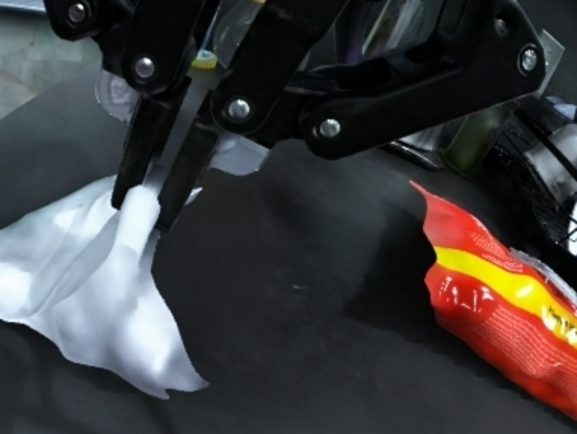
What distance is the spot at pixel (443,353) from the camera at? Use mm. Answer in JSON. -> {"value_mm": 209}
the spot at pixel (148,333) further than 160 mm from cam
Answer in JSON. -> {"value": false}
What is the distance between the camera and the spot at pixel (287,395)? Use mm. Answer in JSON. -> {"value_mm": 151}
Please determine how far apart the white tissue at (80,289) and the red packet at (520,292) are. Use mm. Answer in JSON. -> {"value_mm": 237}
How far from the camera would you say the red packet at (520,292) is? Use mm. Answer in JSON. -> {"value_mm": 192}
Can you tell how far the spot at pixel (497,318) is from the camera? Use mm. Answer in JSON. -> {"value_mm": 184}
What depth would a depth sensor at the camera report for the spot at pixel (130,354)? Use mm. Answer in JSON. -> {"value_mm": 88}
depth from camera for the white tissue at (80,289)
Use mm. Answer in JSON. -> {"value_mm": 85}
